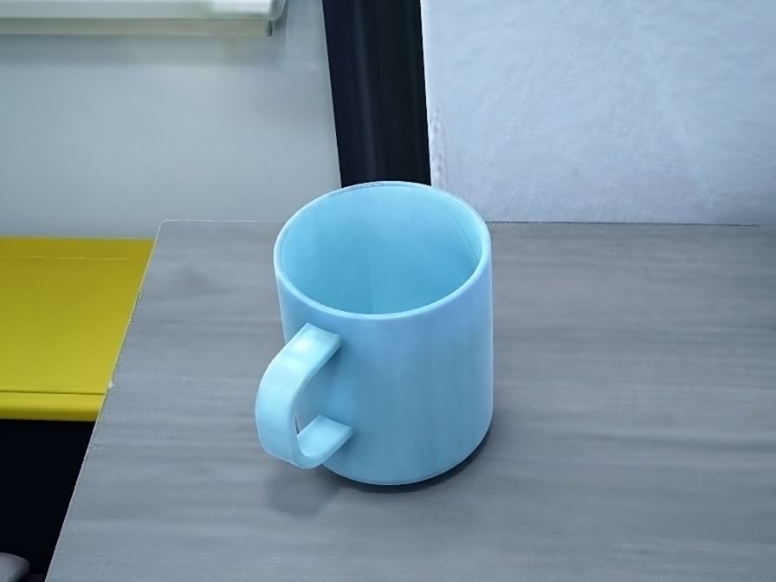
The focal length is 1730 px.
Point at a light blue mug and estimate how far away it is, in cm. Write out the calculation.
Position in the image: (402, 259)
Endpoints: (374, 181), (374, 484)
Size in the image = 484 - 181 = 303 px
True size: about 13.6 cm
Distance from the camera = focal length * true size / size in the image = 1730 * 13.6 / 303 = 77.7 cm
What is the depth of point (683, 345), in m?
0.857
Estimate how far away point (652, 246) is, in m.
0.914
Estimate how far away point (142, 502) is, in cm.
79.5
